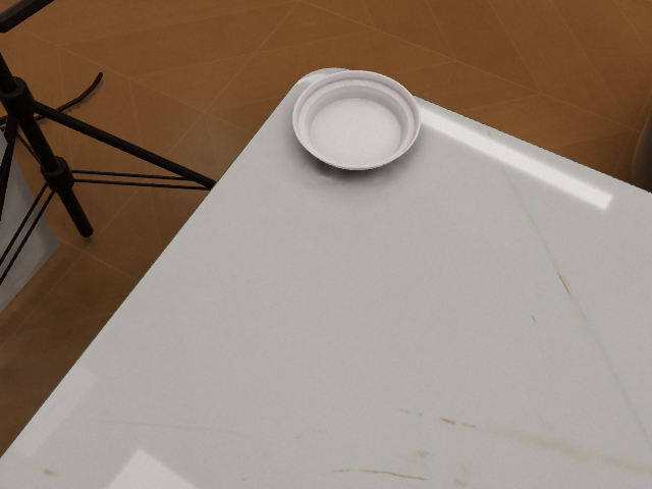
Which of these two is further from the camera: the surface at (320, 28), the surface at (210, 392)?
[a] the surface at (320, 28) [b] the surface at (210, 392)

[a] the surface at (320, 28)

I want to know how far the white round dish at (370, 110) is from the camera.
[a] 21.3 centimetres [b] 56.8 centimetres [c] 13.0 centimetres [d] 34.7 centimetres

[b] 56.8 centimetres

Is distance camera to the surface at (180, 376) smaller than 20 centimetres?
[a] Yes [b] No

[b] No

